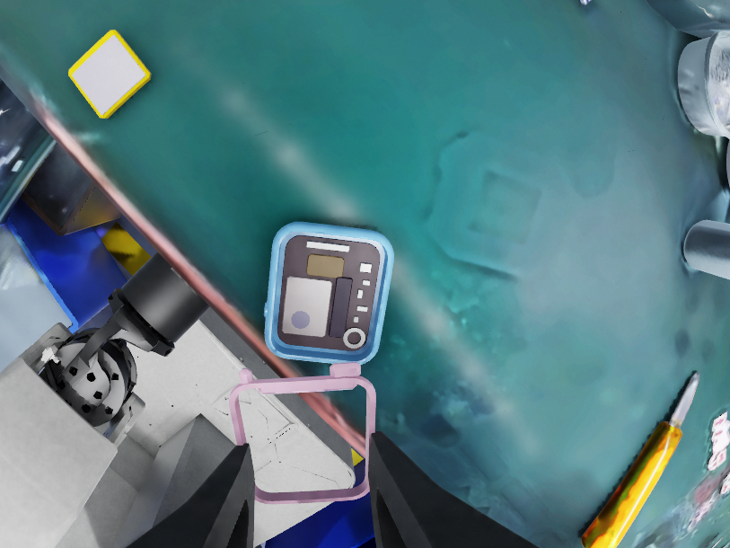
Query: In which direction and by how much should the end effector translate sideways to align with the blue watch case at column 324, row 313?
Result: 6 millimetres to the right.
Query: In which direction and by how much should the end effector translate sideways to align with the squeeze bottle at column 706, row 241?
Result: 164 millimetres to the right.
Query: If the end effector travels 100 millimetres straight along where it's pointed, does it stop short of the blue watch case at column 324, row 313? Answer yes or no.
Result: No.
Query: Estimate how much forward motion is left before the fingertips draw level with the squeeze bottle at column 706, row 241.
Result: 41 millimetres.
